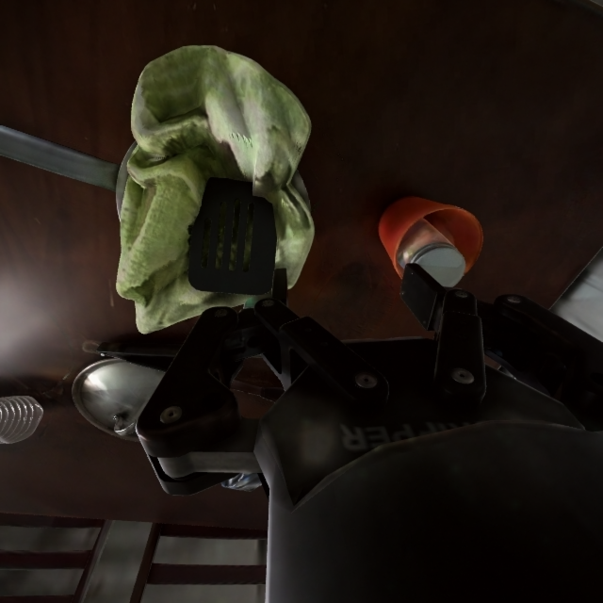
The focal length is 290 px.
### I'd like to know the distance between the point at x=532, y=199 and the light green cloth seen at x=208, y=128. Measure in mm. Number only.
341

### Is the point at x=56, y=407 at less than 340 millimetres from the camera? (yes/no)
no

### Would you say the point at x=426, y=102 sits under 540 millimetres away from the camera? (yes/no)
yes

### please estimate depth for the light green cloth seen at x=208, y=128
Measure in mm. Number only.
189

### Please tell me the depth of the point at x=532, y=199 as seen from the camera. Measure in mm. Number only.
316

### quick check: the point at x=277, y=380 or the point at x=212, y=474 closer to cam?
point at x=212, y=474

### From the viewpoint of this shot, is the point at x=350, y=155 under 400 millimetres away? (yes/no)
yes

